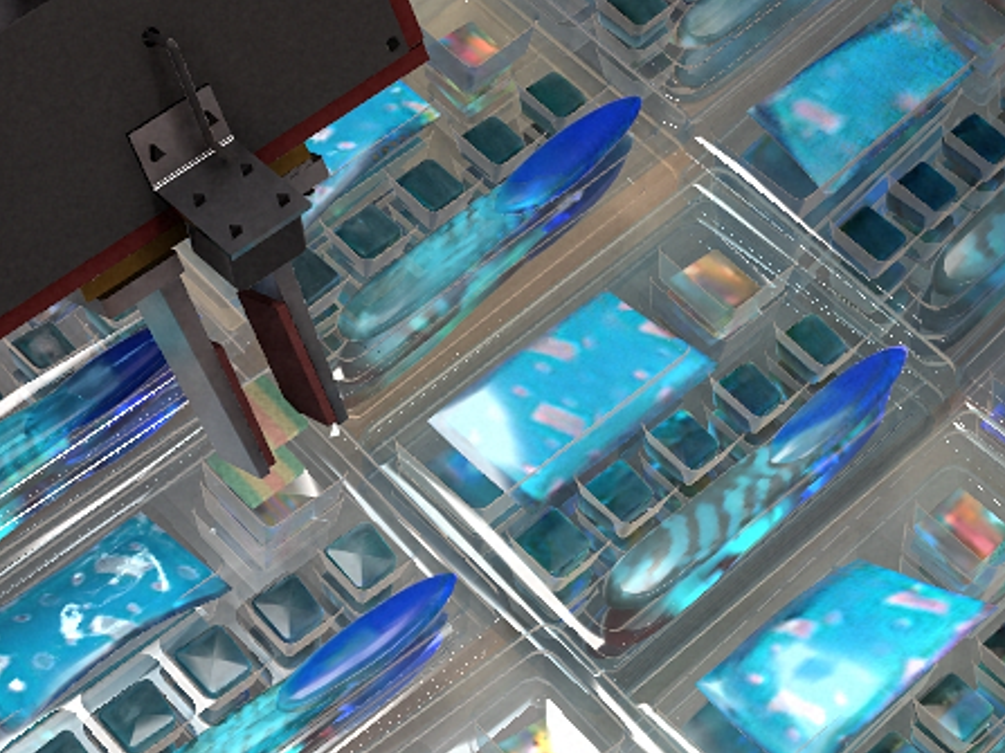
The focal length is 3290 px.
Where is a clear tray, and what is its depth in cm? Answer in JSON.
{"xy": [738, 286], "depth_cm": 103.1}
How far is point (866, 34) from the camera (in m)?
1.06
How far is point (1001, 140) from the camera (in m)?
1.05
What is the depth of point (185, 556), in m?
0.95
